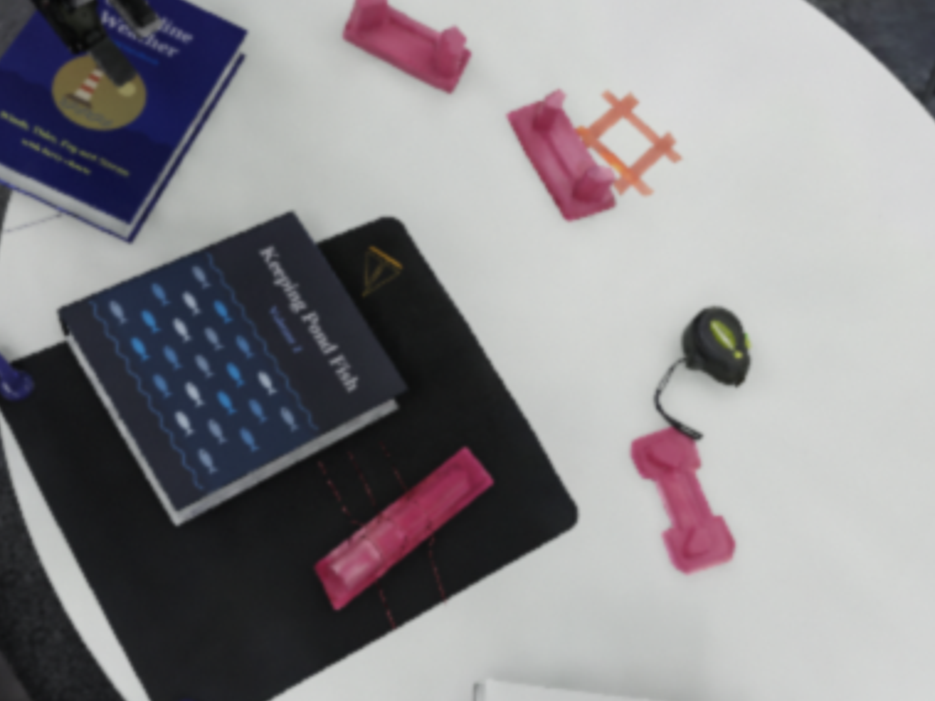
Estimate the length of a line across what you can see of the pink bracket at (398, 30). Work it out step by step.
Physical size ≈ 13.6 cm
Edges: (353, 7), (466, 67)
Apparent size = √((466 − 353)² + (67 − 7)²) = 128 px
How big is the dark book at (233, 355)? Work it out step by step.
Physical size ≈ 24.0 cm
Edges: (113, 419), (347, 295)
Apparent size = √((347 − 113)² + (419 − 295)²) = 265 px
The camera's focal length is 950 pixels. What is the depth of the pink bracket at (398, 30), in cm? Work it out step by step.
Distance = focal length × physical size ÷ apparent size = 950 × 13.6 ÷ 128 = 100.9 cm
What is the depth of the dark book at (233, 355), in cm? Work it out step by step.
Distance = focal length × physical size ÷ apparent size = 950 × 24.0 ÷ 265 = 86.0 cm
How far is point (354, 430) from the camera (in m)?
0.892
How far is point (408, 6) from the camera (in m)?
1.071
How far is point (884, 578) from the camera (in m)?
0.988
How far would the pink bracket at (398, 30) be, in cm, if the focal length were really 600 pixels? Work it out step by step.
Distance = focal length × physical size ÷ apparent size = 600 × 13.6 ÷ 128 = 63.8 cm
